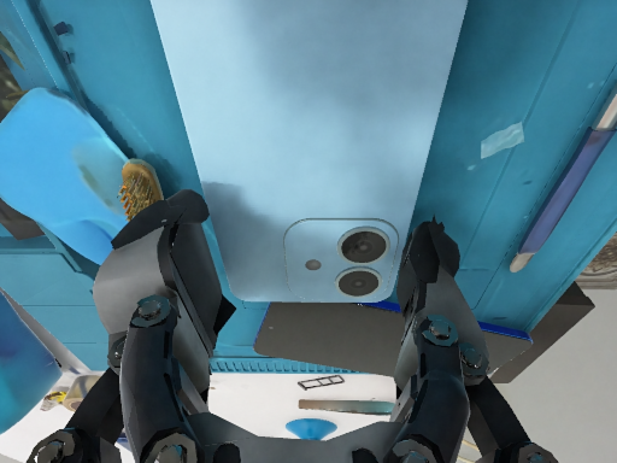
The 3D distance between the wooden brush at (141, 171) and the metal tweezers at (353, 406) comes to 27 centimetres.
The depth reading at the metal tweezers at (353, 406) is 29 centimetres.
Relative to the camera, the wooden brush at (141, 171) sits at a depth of 12 centimetres.
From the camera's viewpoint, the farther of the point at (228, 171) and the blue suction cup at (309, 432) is the blue suction cup at (309, 432).
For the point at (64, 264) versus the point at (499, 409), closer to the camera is the point at (499, 409).
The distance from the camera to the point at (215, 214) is 12 centimetres.
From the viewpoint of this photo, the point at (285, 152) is 10 centimetres away.
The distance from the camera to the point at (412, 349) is 9 centimetres.
